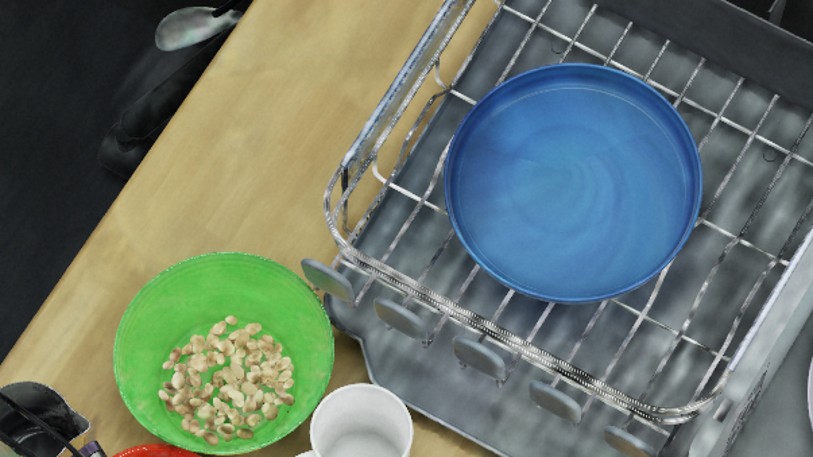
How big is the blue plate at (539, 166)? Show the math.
Physical size ≈ 18.5 cm
Edges: (484, 270), (661, 94)
Size in the image = sqrt((661 - 484)^2 + (270 - 94)^2) = 250 px
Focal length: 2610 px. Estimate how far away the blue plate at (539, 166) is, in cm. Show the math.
Depth = focal length * physical size / size in the image = 2610 * 18.5 / 250 = 193.1 cm
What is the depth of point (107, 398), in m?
1.947
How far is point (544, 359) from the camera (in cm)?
185.6
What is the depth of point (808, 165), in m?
1.963
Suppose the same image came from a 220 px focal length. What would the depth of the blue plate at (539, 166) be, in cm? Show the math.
Depth = focal length * physical size / size in the image = 220 * 18.5 / 250 = 16.3 cm
